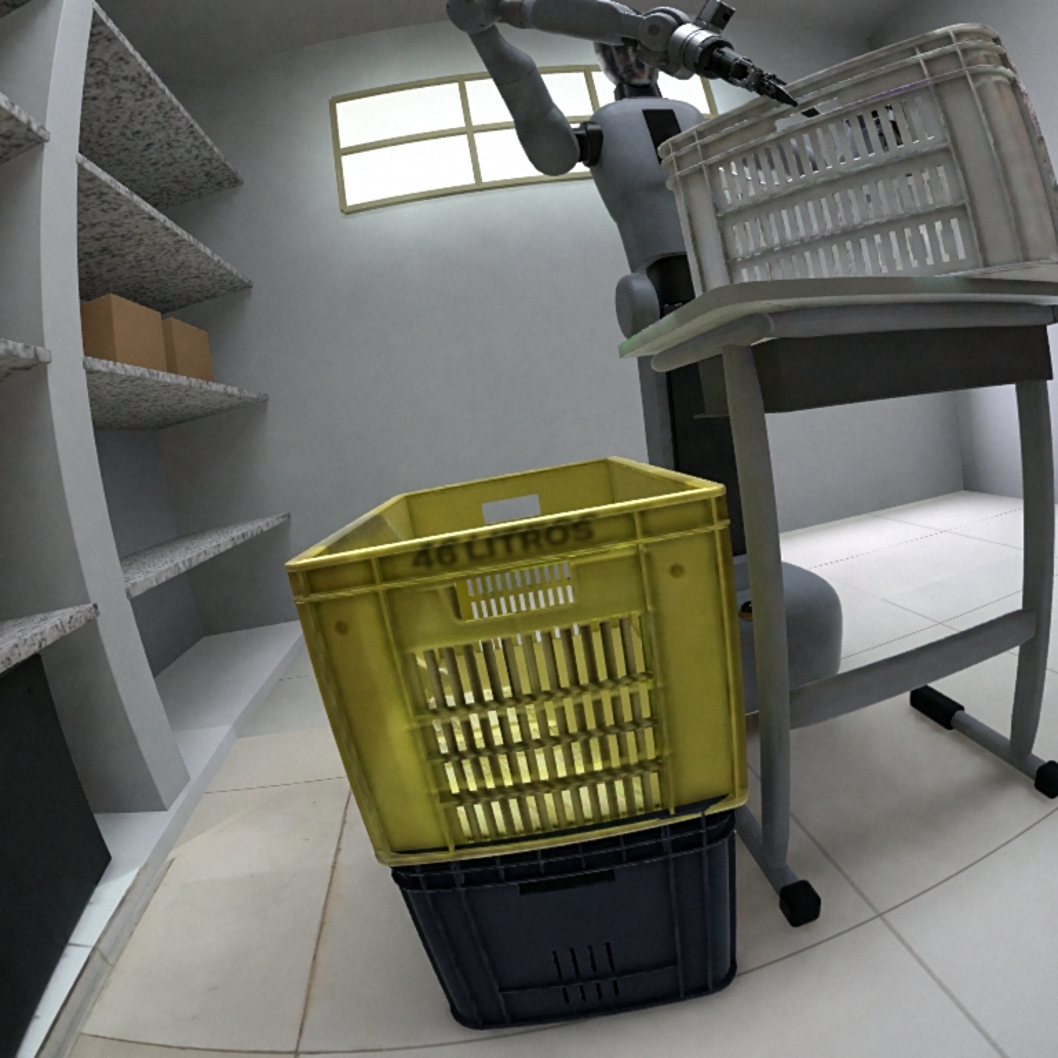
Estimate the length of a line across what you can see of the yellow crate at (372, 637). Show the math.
Actual size ≈ 36.3 cm
Opposite edges: (322, 697), (738, 624)
Size in pixels = √((738 - 322)² + (697 - 624)²) = 422 px
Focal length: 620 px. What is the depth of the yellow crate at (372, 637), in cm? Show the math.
Depth = focal length · actual size / size in pixels = 620 · 36.3 / 422 = 53.3 cm
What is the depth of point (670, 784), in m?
0.527
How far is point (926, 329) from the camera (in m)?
0.602
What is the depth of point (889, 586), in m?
1.833
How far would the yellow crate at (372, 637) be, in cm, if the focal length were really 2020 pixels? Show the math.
Depth = focal length · actual size / size in pixels = 2020 · 36.3 / 422 = 173.8 cm
